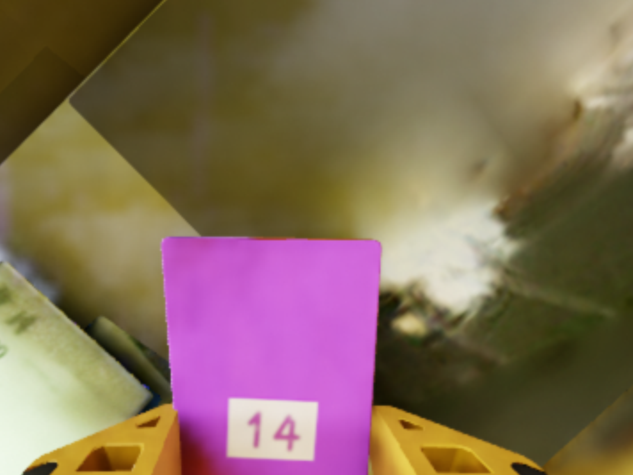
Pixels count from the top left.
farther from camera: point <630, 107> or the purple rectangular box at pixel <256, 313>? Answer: point <630, 107>
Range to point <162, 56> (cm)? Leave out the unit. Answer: 14.1
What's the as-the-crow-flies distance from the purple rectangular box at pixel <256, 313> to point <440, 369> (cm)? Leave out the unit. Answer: 11.4
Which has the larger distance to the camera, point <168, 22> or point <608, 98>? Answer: point <608, 98>
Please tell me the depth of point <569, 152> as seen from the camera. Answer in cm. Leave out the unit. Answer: 18.1
